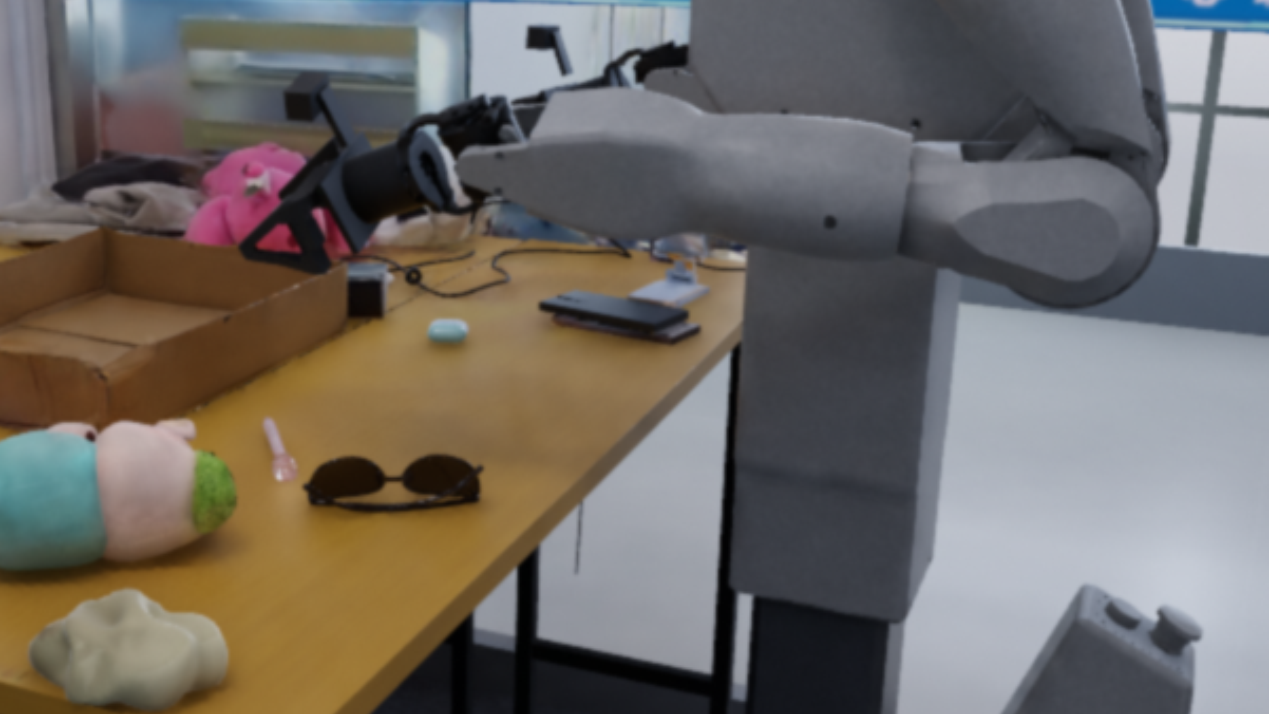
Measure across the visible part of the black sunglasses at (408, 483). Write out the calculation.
Real size ≈ 14.7 cm
Edge pixels: (302, 486), (479, 482)
Size in the image = sqrt((479 - 302)^2 + (486 - 482)^2) = 177 px
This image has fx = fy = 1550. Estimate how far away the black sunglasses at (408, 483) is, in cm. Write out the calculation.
Depth = focal length * real size / size in the image = 1550 * 14.7 / 177 = 128.7 cm
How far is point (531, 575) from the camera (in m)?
2.291
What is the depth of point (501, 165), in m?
1.172
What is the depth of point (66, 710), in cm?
96.0
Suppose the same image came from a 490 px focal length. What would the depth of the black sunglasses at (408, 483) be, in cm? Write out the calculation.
Depth = focal length * real size / size in the image = 490 * 14.7 / 177 = 40.7 cm
